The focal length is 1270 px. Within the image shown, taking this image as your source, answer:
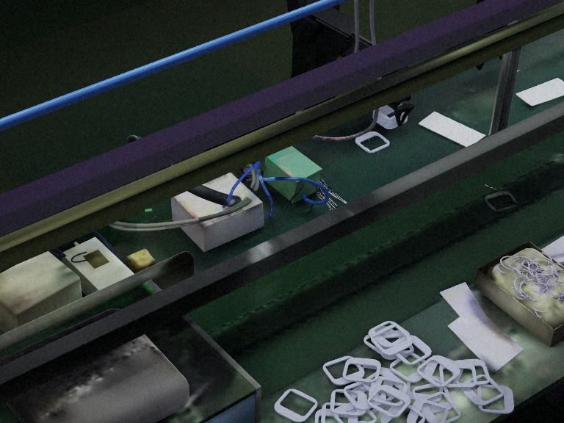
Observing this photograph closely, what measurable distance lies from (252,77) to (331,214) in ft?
8.855

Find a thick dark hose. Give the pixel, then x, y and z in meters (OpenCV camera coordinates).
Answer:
(200,189), at (-0.216, -0.057, 3.346)

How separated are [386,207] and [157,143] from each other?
101.5 cm

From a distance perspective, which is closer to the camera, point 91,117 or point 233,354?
point 233,354

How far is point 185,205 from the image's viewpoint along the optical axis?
346.2 centimetres

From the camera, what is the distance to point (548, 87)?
4.125 m

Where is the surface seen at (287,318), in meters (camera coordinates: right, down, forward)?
(0.014, 0.277, 3.289)

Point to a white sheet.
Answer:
[554,85]

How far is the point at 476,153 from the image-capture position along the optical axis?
3.087m

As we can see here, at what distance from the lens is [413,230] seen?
11.719 ft

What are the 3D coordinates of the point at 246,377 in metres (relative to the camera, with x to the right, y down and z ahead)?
(-0.083, 0.388, 2.956)

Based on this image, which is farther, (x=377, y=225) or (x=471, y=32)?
(x=377, y=225)

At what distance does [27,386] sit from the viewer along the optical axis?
2.527m

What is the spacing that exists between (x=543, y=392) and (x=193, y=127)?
143.1cm

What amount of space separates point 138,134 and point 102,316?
228.3 centimetres

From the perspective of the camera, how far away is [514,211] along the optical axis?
3648mm

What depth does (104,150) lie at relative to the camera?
200.35 inches

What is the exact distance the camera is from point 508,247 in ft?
11.569

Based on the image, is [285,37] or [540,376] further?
[285,37]
